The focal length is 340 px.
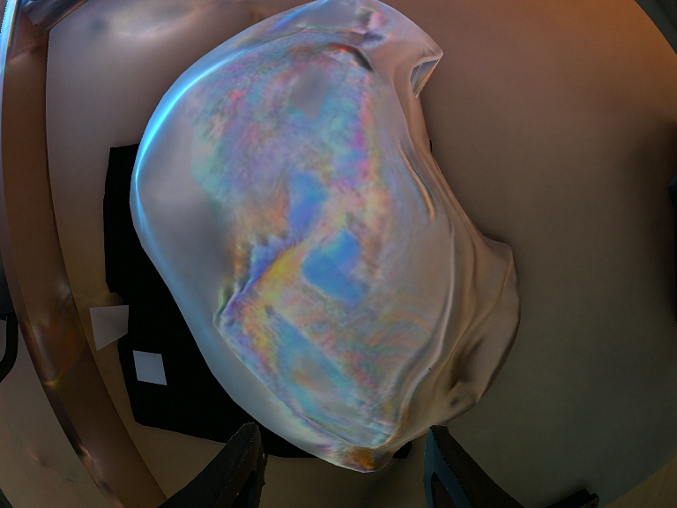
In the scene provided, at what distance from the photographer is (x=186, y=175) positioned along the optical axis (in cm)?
15.0

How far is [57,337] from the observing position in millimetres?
269

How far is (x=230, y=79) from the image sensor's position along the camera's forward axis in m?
0.15

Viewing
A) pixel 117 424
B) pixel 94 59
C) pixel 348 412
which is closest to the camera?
pixel 348 412

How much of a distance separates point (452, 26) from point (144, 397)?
0.50m

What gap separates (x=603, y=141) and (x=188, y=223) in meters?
0.38

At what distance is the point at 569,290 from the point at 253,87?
12.69 inches

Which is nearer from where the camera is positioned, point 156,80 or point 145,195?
point 145,195

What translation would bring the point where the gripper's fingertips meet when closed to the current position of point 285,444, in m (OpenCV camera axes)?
(-0.055, 0.136, 0.206)

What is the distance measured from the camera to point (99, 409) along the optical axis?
0.964 feet

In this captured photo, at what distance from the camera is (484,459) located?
0.980 feet

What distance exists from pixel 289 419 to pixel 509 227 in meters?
0.24

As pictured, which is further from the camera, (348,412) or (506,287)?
(506,287)

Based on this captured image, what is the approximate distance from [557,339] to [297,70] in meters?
0.33

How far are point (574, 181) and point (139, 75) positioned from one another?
453 millimetres

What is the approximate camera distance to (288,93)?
14.8 cm

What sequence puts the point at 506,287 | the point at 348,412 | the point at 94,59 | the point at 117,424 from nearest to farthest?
the point at 348,412 < the point at 506,287 < the point at 94,59 < the point at 117,424

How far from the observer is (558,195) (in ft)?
0.88

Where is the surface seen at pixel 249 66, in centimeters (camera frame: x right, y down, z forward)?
(-4.7, -9.9, 15.4)

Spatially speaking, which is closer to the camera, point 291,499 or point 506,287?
point 506,287

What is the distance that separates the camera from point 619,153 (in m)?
0.26

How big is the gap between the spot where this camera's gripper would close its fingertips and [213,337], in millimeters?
110

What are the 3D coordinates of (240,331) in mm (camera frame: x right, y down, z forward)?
(-49, 38, 158)

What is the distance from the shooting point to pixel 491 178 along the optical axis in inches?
10.65

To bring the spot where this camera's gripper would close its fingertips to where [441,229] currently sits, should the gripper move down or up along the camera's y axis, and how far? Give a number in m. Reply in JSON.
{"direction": "up", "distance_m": 0.067}

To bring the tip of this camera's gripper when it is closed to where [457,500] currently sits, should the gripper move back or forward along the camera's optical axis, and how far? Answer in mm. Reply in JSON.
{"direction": "back", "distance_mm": 31}

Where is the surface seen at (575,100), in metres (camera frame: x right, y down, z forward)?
(0.242, -0.157, 0.257)
